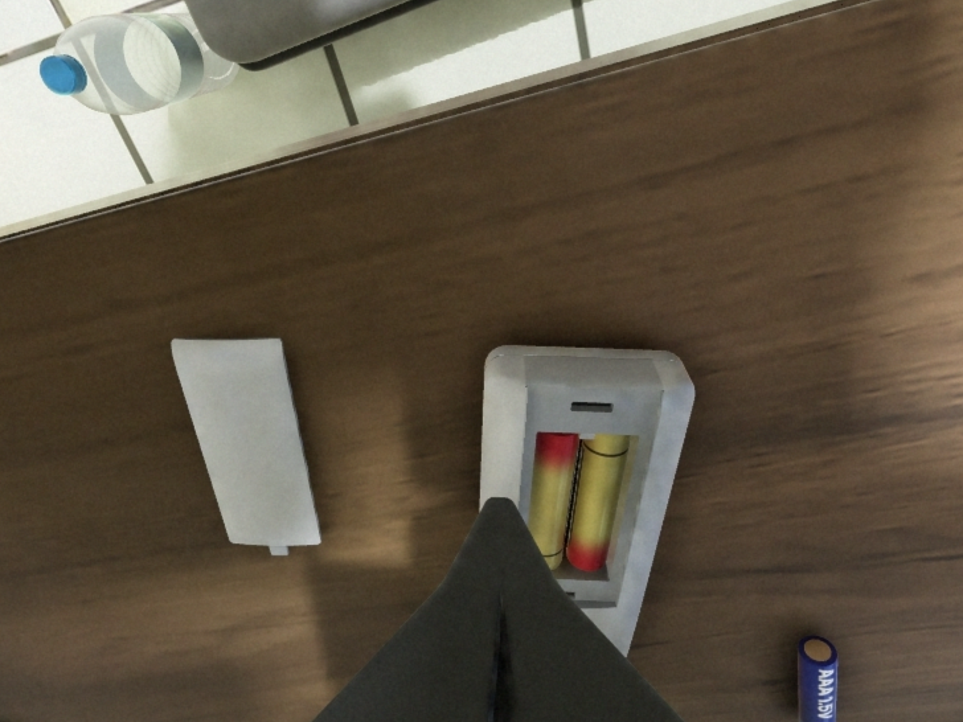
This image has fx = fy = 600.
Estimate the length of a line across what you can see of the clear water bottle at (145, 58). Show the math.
Actual size ≈ 10.0 cm
Edges: (145, 13), (147, 110)
Apparent size = sqrt((147 - 145)^2 + (110 - 13)^2) = 97 px
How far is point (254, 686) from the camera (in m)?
0.212
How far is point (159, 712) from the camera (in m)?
0.223
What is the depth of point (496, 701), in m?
0.092
